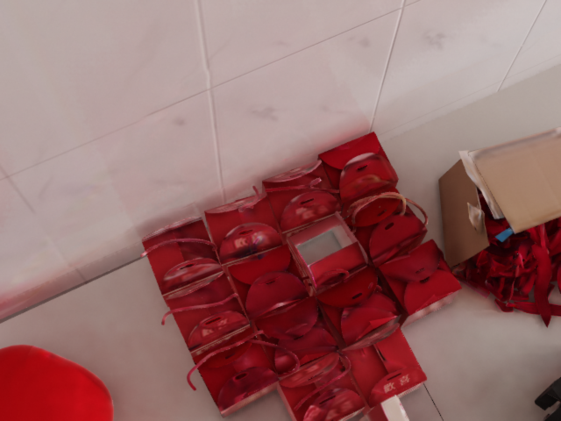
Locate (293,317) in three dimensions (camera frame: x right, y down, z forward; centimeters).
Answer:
(1.9, 15.6, 135.2)

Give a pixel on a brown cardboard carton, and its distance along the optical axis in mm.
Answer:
[506,184], 1305 mm

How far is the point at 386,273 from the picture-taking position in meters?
1.38

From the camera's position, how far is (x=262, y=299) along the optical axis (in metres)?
1.36

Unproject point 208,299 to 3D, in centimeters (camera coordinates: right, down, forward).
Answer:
(-10.7, 13.1, 137.2)

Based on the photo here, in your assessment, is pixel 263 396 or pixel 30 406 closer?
pixel 30 406

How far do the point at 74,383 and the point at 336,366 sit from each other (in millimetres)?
371

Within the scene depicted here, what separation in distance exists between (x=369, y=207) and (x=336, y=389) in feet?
0.95

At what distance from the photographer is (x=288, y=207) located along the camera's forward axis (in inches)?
54.62

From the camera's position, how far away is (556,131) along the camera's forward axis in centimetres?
133.6

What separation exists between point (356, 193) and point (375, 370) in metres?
0.27

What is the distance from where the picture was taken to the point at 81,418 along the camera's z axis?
1.28 meters

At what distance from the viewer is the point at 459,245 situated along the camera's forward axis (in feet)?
4.62

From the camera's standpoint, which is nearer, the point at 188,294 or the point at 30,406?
the point at 30,406

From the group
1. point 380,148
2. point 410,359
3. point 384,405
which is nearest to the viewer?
point 384,405

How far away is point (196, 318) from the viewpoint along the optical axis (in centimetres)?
136.4

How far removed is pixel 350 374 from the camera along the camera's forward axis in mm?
1366

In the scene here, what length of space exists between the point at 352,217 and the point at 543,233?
0.28 metres
